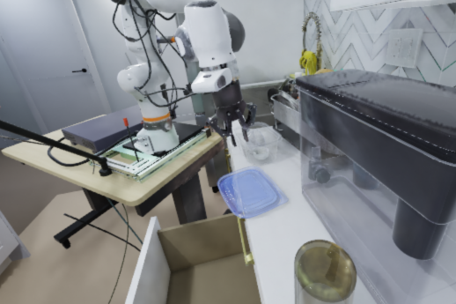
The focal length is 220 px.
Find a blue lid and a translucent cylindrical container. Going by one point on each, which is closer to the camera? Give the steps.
Blue lid: pixel (255, 199), depth: about 46.4 cm
Translucent cylindrical container: pixel (327, 267), depth: about 24.7 cm
Compare the depths: 24.7 < 46.4
Closer to the camera: translucent cylindrical container
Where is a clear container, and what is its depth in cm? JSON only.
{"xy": [415, 213], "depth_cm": 19.7}
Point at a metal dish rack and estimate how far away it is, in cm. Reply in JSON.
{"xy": [292, 121], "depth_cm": 62.7}
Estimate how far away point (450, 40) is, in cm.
60.6
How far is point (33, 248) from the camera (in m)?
1.509
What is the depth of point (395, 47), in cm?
77.4
